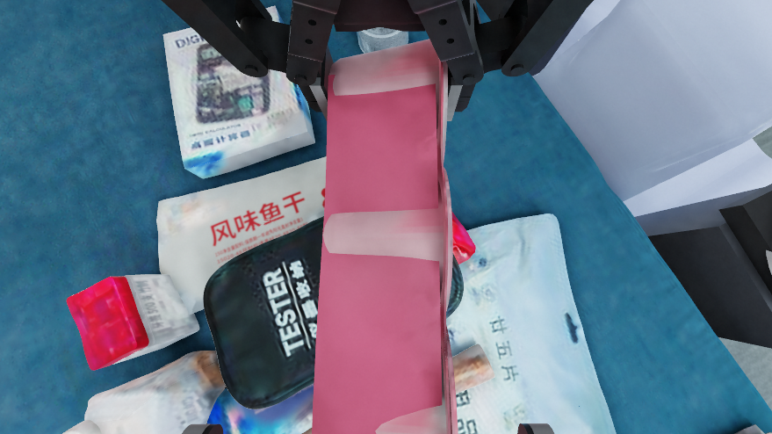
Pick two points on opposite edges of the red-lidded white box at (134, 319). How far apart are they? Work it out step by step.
Physical span ~ 7.1 cm
Edge pixels: (119, 276), (146, 353)
Apparent span = sqrt((146 - 119)**2 + (353 - 276)**2) = 82 px
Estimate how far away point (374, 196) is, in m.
0.143
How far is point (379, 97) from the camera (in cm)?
15.0
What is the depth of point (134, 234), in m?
0.353
